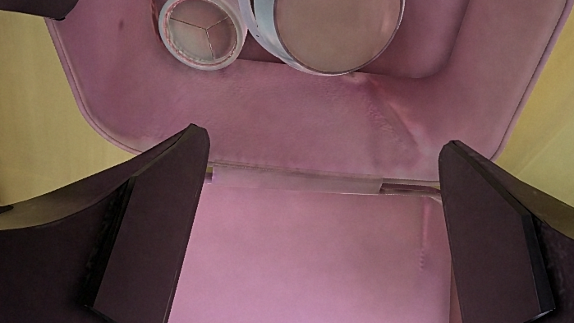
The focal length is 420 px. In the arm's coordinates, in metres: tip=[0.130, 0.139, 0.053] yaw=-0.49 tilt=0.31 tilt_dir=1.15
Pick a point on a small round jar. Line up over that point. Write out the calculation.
Small round jar: pixel (210, 16)
Going straight down, the gripper lands at: (330, 36)
Offset right in the image ≈ -0.067 m
Offset up in the image ≈ -0.010 m (as if seen from straight overhead; perspective puts the point's pixel above the landing spot)
Image right, in the arm's axes = (cos(yaw), sin(yaw)) = (cos(-0.49), sin(-0.49)) = (0.882, -0.471)
Image up, in the arm's axes = (-sin(yaw), cos(yaw)) = (0.471, 0.882)
Move = offset right × image right + offset up × image up = -0.067 × (0.882, -0.471) + (-0.010) × (0.471, 0.882) = (-0.064, 0.023) m
Target = tip + move = (0.130, 0.139) + (-0.064, 0.023) = (0.066, 0.162) m
Distance to move = √((-0.064)² + 0.023²) = 0.068 m
Lined up before moving (within 0.02 m)? 0.068 ≥ 0.02, so no
